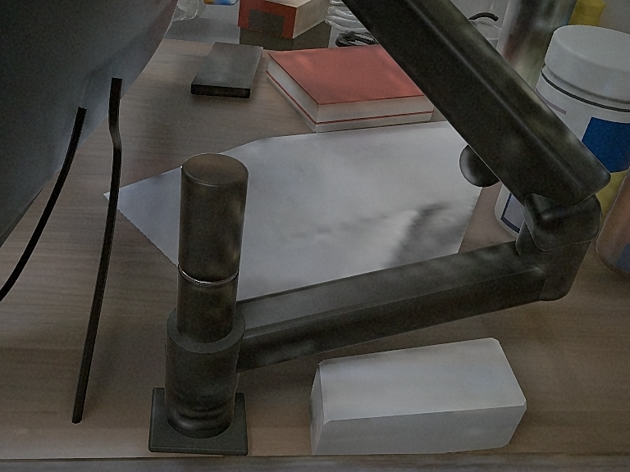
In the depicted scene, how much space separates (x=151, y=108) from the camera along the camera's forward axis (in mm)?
833

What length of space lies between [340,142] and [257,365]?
1.463 feet

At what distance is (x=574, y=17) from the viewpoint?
0.929 metres

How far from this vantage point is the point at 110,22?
0.434 m

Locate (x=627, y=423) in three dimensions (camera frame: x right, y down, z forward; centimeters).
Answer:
(24.0, 14.4, 53.2)

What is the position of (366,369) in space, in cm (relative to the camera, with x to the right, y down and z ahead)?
(3.5, 9.1, 47.4)

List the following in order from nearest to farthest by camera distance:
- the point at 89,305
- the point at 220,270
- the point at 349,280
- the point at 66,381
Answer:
the point at 220,270
the point at 349,280
the point at 66,381
the point at 89,305

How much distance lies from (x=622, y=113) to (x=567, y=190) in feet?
0.761

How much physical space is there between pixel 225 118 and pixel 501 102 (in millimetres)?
468

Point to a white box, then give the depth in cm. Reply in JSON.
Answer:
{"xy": [481, 401], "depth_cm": 46.5}

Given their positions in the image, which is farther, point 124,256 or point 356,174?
point 356,174

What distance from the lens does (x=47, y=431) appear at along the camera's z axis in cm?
45.2

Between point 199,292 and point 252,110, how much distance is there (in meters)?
0.517

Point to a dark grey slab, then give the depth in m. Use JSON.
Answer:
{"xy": [232, 61], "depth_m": 0.947}

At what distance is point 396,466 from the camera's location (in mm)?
420

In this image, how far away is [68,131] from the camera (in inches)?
17.65

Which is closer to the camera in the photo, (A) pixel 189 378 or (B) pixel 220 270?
(B) pixel 220 270

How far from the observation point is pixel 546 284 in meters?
0.462

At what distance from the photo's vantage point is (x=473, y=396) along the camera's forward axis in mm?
468
